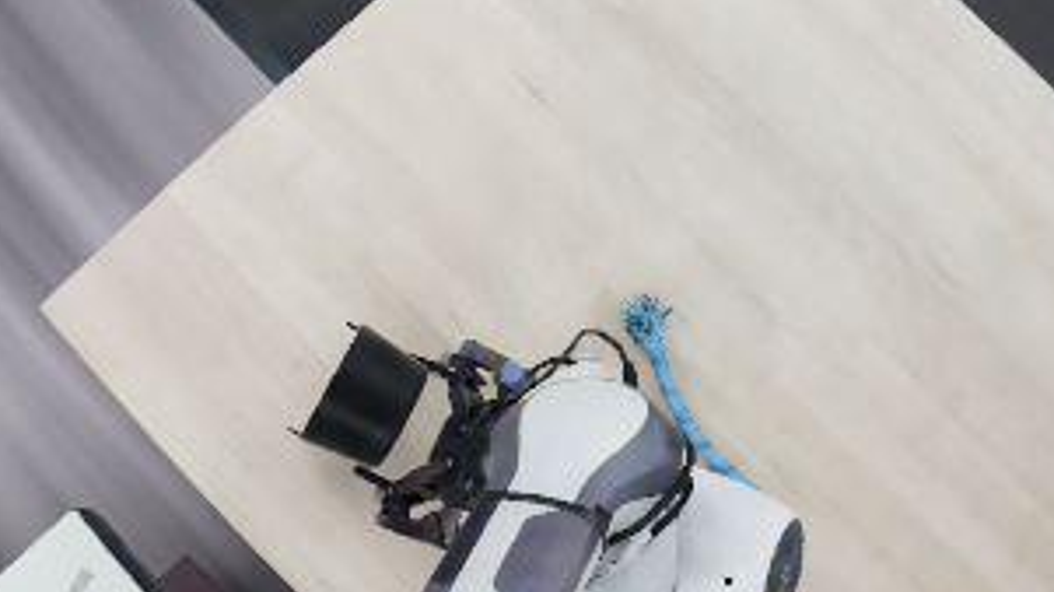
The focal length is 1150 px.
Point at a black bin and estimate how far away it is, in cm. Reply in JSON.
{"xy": [355, 394], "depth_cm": 76.0}
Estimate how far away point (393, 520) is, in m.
0.777
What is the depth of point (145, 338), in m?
0.922
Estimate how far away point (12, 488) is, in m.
1.660
